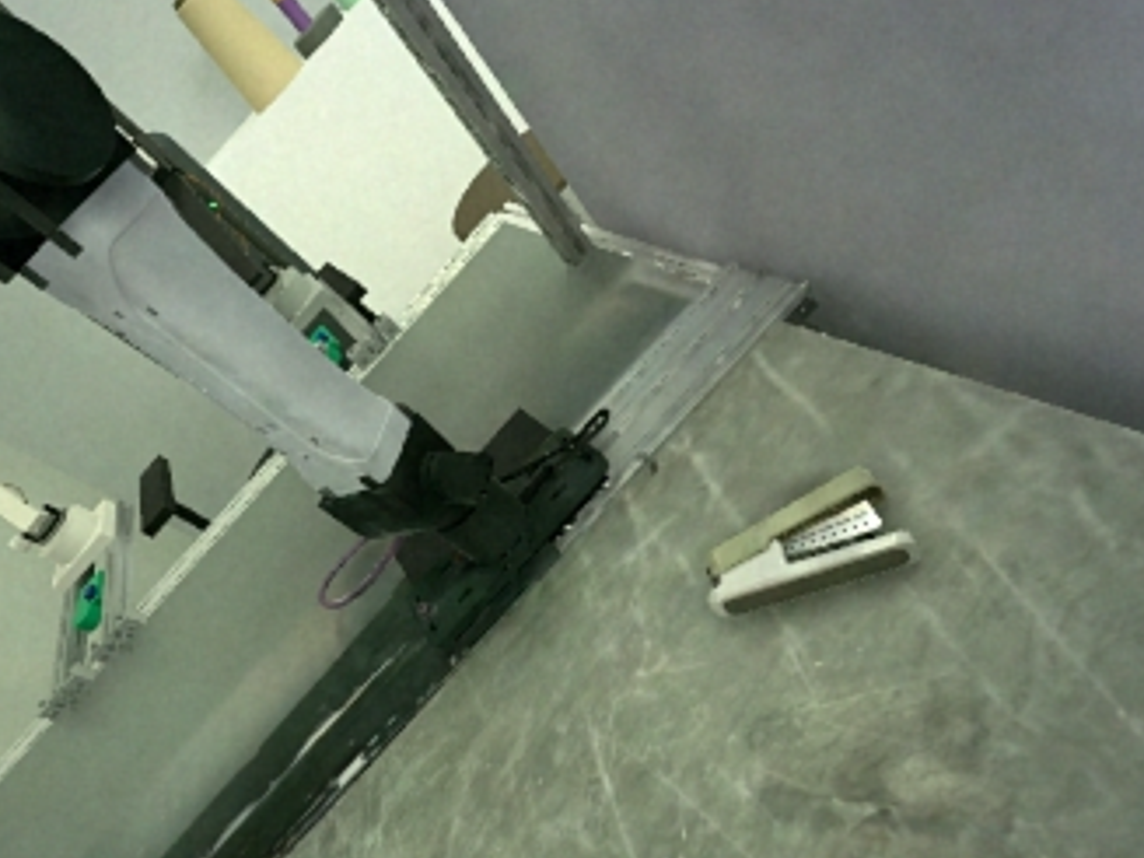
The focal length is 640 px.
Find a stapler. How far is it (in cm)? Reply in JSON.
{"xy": [830, 541], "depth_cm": 35.3}
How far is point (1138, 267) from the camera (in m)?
0.28
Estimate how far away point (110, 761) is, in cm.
75.5
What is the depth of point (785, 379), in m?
0.45
